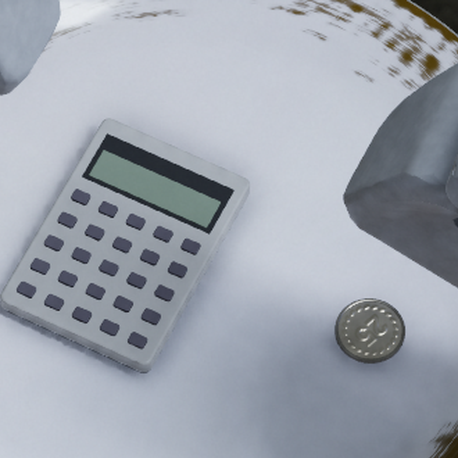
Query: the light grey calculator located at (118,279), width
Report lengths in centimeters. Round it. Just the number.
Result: 6
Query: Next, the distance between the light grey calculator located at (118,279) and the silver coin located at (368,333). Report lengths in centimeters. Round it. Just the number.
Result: 9
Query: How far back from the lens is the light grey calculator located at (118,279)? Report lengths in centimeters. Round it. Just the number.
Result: 116
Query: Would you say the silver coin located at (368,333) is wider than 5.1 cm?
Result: no
